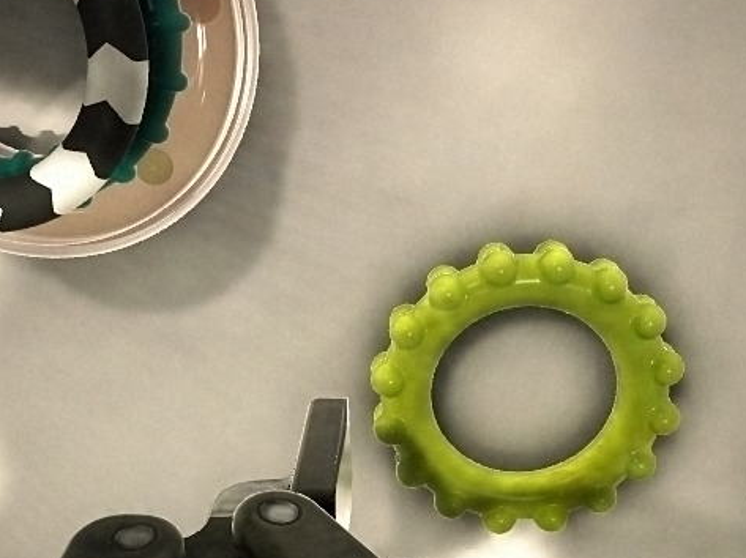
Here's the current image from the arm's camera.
Specify the displacement of the fingertips to point [637, 54], resolved along the gripper's left-right, up-down and forward-back axes.
Go 0.7 in to the right, 2.8 in up and 1.0 in forward.
Tell me whether point [48, 467] sits left of the fingers. Write 1 for yes and 0 for no.
1
How far is point [421, 35] displaced sideways from the gripper fingers?
Roughly 1.0 in to the left.
How far away along the pointing direction is point [48, 467] from the gripper fingertips?
1.0 in forward.
Give the up/down error between the gripper's forward axis and point [421, 35], measured in the wrist camera view.
I'd say 2.9 in up.
